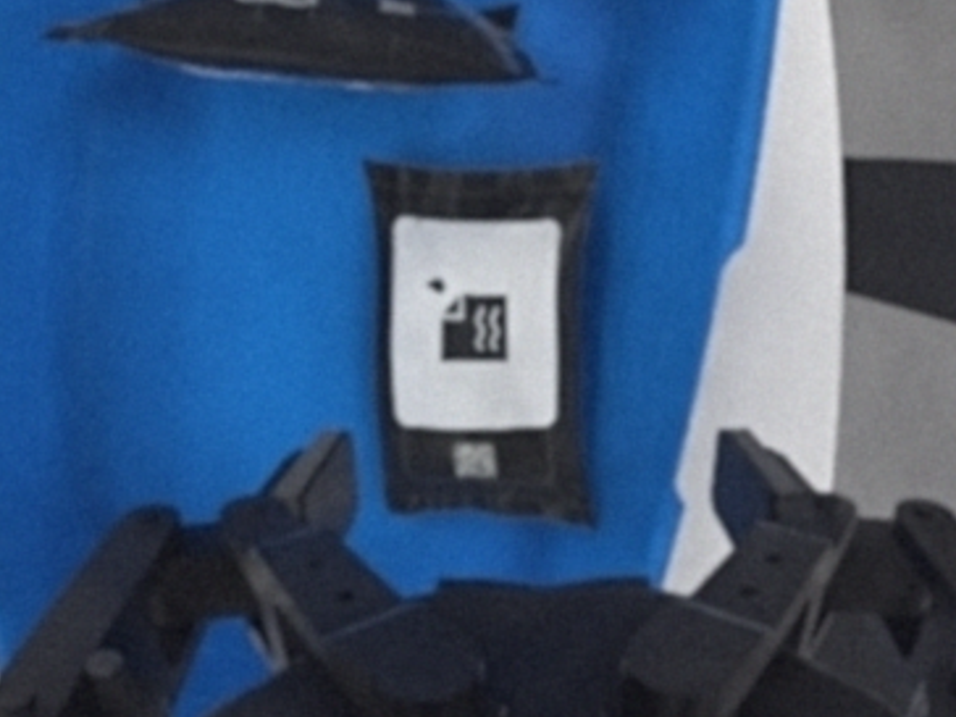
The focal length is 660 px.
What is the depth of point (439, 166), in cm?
22.9
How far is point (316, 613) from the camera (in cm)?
7.0
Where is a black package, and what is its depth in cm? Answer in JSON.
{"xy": [497, 305], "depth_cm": 21.4}
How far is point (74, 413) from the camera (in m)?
0.20
